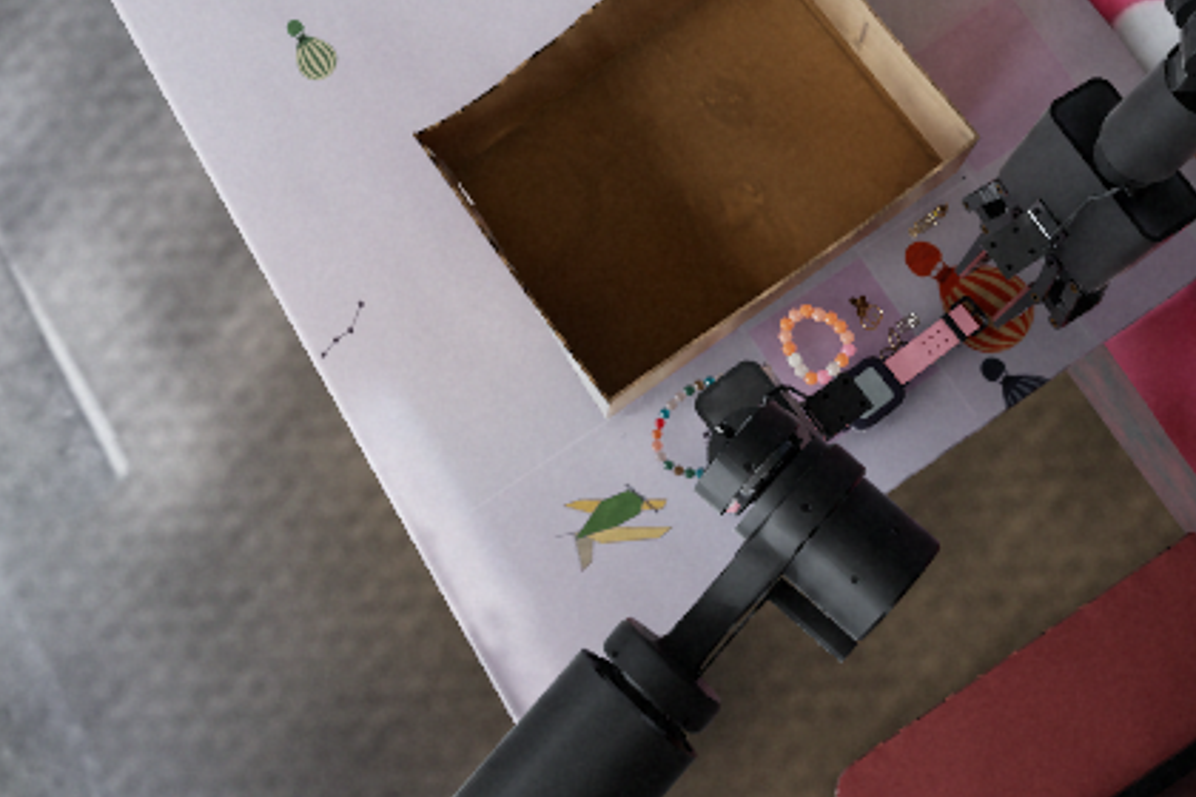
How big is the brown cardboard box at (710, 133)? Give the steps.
True size ≈ 31.5 cm
Opposite edges: (512, 274), (876, 16)
Apparent size = sqrt((876 - 512)^2 + (274 - 16)^2) = 446 px
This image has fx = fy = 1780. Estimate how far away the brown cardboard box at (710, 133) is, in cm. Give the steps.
Depth = focal length * true size / apparent size = 1780 * 31.5 / 446 = 125.7 cm
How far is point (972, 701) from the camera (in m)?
1.553
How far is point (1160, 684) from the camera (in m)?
1.541
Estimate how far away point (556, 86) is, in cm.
128.0
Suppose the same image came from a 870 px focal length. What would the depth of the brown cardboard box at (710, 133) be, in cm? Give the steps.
Depth = focal length * true size / apparent size = 870 * 31.5 / 446 = 61.4 cm
